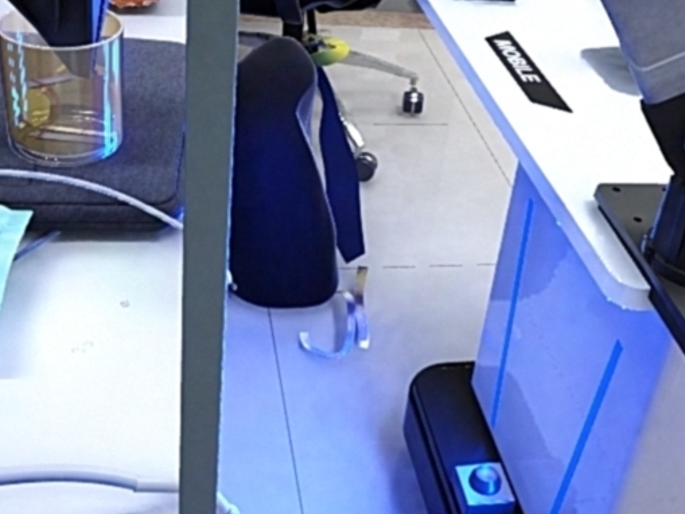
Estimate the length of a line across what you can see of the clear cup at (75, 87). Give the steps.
True span ≈ 7.4 cm
Edge pixels: (3, 87), (122, 87)
Span in the image = 122 − 3 = 119 px
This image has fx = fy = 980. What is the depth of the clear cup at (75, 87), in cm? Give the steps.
Distance = focal length × true span ÷ span in the image = 980 × 7.4 ÷ 119 = 60.9 cm
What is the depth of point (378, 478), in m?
1.443
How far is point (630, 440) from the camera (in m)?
0.946
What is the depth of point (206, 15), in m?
0.265
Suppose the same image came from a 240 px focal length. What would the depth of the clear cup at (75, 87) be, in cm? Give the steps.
Distance = focal length × true span ÷ span in the image = 240 × 7.4 ÷ 119 = 14.9 cm
